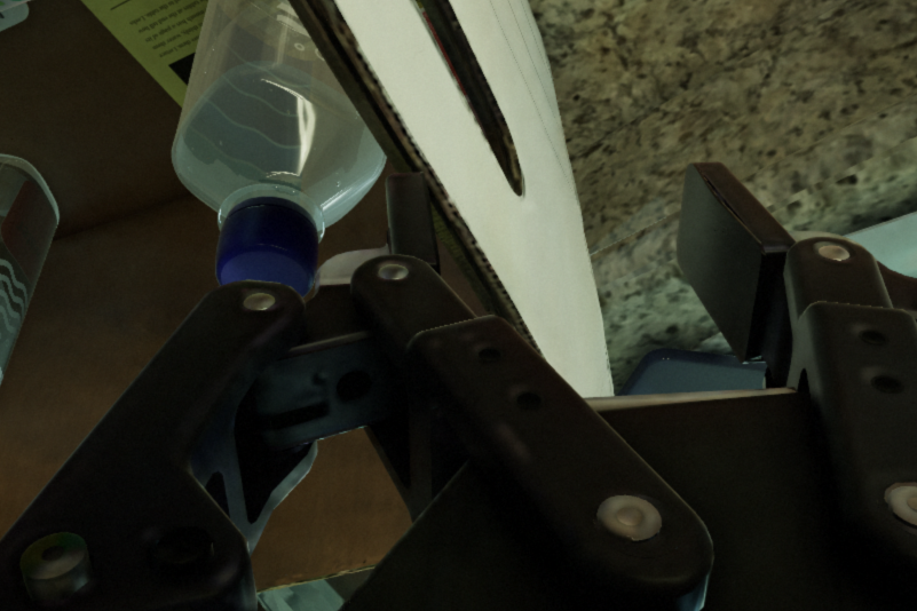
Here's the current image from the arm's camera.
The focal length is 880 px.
(1) Do you know how far the fingertips are from the point at (212, 224) in inches?
Solution: 14.5 inches.
(2) Which way should the end effector shift to line up with the point at (594, 342), left or right?
Solution: Right.
(3) What about the point at (673, 113), within 29 inches of the jaw tips? Return a boolean.
Solution: True
(4) wrist cam: the point at (594, 342) above or below the jaws' center line, how far
Use inches.
Solution: 4.0 inches down.
(5) how far do I still have to push forward to be even with the point at (594, 342)
Use inches.
Solution: 4.1 inches.
